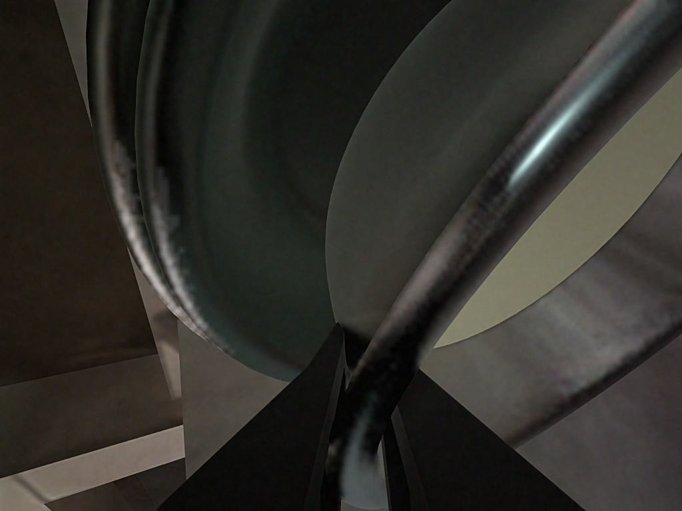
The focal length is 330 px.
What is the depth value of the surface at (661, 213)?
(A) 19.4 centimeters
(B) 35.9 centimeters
A

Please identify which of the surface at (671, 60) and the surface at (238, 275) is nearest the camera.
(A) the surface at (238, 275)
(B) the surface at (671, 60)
B

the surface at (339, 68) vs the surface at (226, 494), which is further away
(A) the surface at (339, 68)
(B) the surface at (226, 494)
A

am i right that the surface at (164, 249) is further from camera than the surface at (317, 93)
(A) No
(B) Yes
A

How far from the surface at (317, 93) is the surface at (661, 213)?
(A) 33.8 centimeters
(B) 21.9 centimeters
B

